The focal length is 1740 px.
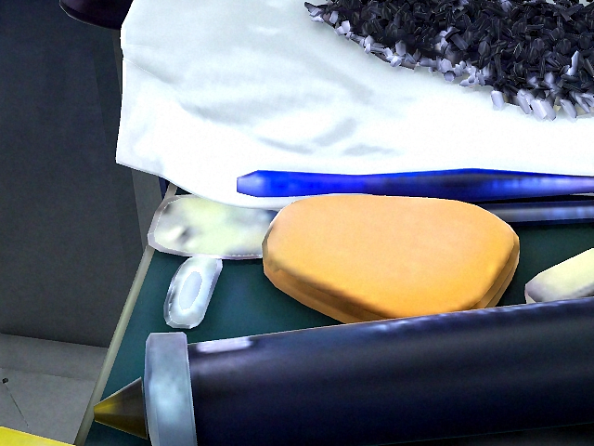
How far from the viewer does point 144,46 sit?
68.4 cm

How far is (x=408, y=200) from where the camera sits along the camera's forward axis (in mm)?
591

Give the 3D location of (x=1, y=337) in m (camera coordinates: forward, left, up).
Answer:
(1.242, 0.210, -0.082)

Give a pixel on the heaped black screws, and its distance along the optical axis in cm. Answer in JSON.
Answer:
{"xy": [532, 55], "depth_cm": 63.8}

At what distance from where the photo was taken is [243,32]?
669 millimetres

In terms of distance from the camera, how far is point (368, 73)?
64.9 centimetres

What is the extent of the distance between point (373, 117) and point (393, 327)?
135 mm

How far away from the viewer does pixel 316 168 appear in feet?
2.009

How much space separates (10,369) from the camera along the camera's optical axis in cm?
122.1

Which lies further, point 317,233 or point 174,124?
point 174,124

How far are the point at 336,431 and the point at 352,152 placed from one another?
140mm

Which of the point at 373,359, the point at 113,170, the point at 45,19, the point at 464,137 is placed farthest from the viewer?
the point at 113,170

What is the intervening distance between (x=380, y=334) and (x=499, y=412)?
0.042m

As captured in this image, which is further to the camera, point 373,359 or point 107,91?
point 107,91

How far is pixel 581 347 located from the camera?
0.510m

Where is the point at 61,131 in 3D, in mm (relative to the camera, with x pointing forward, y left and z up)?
(1086, 147, 57)

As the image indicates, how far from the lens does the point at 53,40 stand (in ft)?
3.390

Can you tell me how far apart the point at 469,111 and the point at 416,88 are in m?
0.023

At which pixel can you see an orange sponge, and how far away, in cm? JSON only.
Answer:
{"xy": [363, 282], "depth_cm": 56.9}
